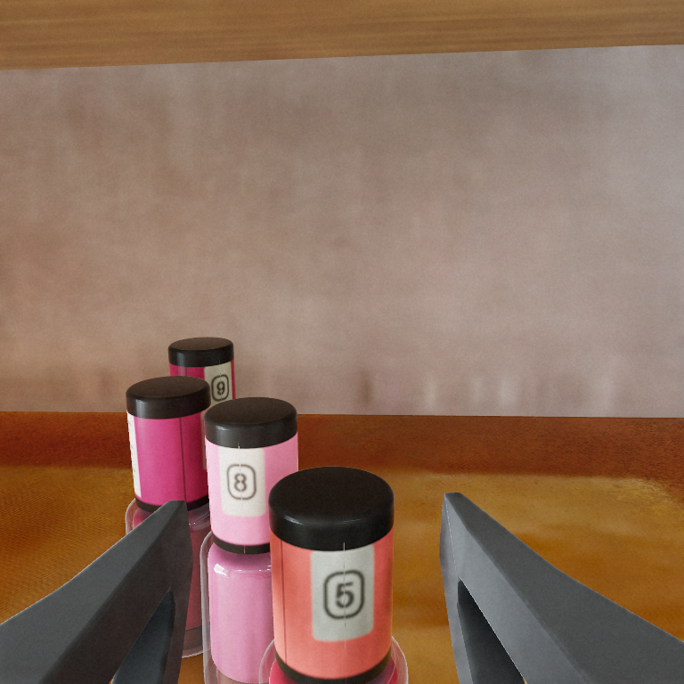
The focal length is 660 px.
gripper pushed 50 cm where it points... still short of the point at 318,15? no
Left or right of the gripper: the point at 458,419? right
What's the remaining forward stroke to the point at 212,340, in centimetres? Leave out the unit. 11.7
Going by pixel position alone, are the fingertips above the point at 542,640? yes
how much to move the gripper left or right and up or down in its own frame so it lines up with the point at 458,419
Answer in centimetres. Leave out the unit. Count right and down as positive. 7.7, 11.7
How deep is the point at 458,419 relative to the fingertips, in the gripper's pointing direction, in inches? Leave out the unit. 8.5
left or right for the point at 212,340 left
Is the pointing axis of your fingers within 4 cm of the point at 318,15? no
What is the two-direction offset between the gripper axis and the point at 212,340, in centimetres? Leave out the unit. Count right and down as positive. -3.6, 1.9
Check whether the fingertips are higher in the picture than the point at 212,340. no
